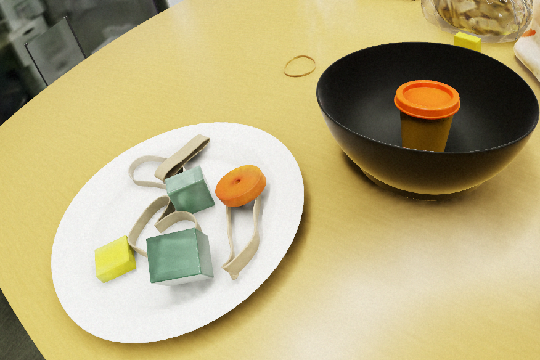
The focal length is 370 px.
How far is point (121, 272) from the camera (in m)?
0.270
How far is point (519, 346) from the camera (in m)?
0.191
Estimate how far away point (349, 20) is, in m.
0.520
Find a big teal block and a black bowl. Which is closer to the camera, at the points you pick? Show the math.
Big teal block: pixel (164, 261), depth ≈ 23.5 cm
Black bowl: pixel (493, 96), depth ≈ 28.4 cm
Compare the depths: 23.5 < 28.4
Answer: big teal block
